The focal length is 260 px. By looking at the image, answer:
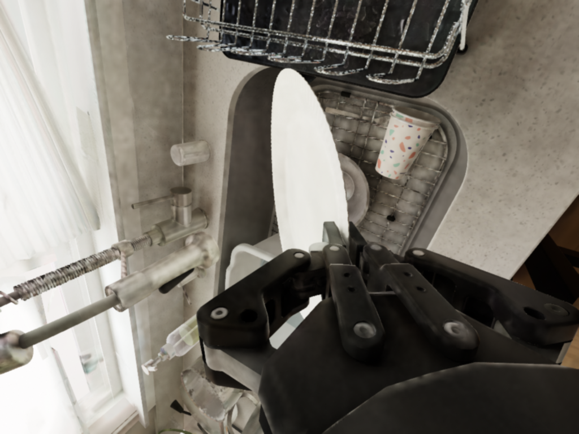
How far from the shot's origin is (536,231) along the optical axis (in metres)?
0.30

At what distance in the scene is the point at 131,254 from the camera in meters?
0.48

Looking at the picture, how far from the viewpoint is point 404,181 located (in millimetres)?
584

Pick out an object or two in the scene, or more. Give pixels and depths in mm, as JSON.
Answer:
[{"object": "faucet", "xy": [186, 222], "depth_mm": 561}, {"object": "paper cup", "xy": [410, 117], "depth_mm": 441}, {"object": "white speckled cup", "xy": [391, 165], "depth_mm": 502}, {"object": "tap lever", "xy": [182, 200], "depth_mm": 532}, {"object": "wire sink grid", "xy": [389, 218], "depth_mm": 604}, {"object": "tap spout", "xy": [172, 272], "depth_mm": 310}]

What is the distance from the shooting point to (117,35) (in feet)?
1.31

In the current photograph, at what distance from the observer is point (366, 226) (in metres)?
0.67

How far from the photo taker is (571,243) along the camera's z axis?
97.5cm

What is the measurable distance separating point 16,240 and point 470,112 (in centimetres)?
68.1

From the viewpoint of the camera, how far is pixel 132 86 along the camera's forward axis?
0.45 m

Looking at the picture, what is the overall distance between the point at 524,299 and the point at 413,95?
0.25 metres

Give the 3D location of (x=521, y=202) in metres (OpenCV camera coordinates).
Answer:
(0.271, -0.018, 0.301)

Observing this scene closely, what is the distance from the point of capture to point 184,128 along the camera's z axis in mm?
557

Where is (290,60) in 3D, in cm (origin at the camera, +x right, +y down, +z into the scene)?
(0.1, -14.3, 23.6)

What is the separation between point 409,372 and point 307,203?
0.584ft

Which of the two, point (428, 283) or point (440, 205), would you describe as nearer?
point (428, 283)

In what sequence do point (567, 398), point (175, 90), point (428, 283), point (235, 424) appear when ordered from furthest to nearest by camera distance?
1. point (235, 424)
2. point (175, 90)
3. point (428, 283)
4. point (567, 398)

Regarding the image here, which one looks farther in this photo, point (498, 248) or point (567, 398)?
point (498, 248)

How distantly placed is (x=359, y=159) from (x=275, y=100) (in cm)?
38.3
